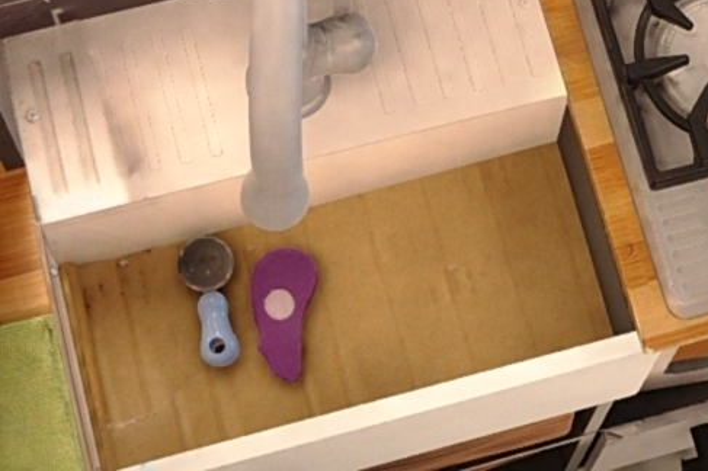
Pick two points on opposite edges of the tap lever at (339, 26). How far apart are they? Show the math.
True span ≈ 2.7 cm
Endpoints: (323, 30), (367, 20)
Span in the image = √((367 − 323)² + (30 − 20)²) = 45 px
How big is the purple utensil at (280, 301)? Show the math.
True span ≈ 7.4 cm
Endpoints: (269, 364), (290, 248)
Span in the image = √((290 − 269)² + (364 − 248)²) = 118 px
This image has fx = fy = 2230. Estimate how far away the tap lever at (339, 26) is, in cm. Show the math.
Depth = focal length × true span / span in the image = 2230 × 2.7 / 45 = 133.8 cm
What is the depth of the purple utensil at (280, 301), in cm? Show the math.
Depth = focal length × true span / span in the image = 2230 × 7.4 / 118 = 139.8 cm
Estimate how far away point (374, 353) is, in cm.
137.3
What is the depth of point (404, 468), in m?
1.55
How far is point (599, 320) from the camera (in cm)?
138.5
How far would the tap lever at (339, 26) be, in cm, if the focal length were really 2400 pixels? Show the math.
Depth = focal length × true span / span in the image = 2400 × 2.7 / 45 = 144.0 cm
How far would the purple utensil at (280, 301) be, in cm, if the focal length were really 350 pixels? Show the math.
Depth = focal length × true span / span in the image = 350 × 7.4 / 118 = 21.9 cm
